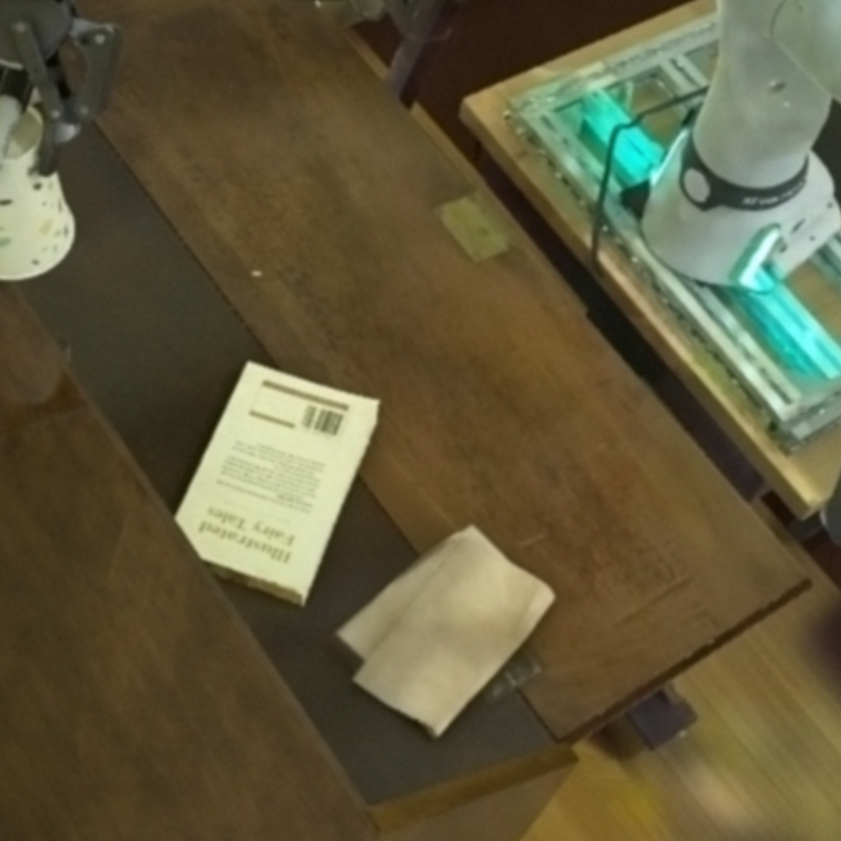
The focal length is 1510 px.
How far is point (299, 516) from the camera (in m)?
1.295
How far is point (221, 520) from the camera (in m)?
1.286
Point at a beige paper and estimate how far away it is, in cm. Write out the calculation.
Pixel: (425, 676)
Opposite edges: (394, 581), (494, 673)
Apparent size = sqrt((494 - 394)^2 + (673 - 581)^2) = 136 px
True size ≈ 11.9 cm
Distance = focal length * true size / apparent size = 1510 * 11.9 / 136 = 132.1 cm
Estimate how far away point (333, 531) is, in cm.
132.2
